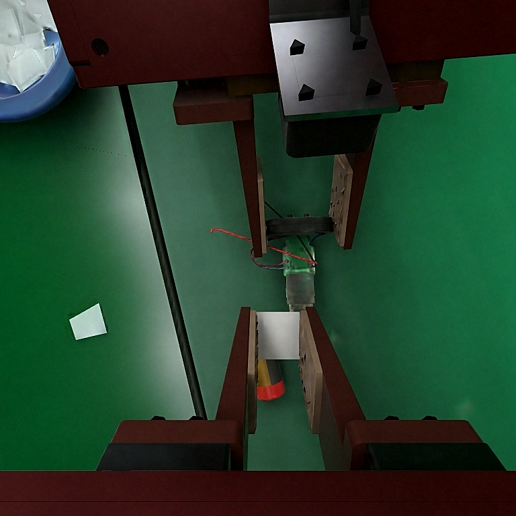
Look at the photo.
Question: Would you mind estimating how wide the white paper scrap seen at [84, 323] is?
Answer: Around 18 millimeters

